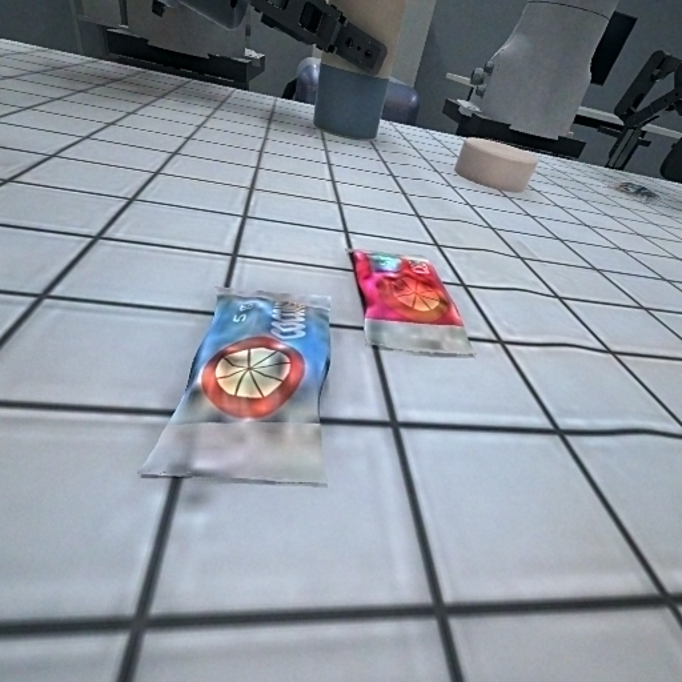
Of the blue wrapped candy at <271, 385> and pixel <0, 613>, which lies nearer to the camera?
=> Pixel <0, 613>
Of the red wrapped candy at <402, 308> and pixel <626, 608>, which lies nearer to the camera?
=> Pixel <626, 608>
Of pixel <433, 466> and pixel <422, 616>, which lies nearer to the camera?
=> Pixel <422, 616>
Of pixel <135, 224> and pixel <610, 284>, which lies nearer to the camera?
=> Pixel <135, 224>
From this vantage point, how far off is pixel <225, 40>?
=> Approx. 49.4 cm
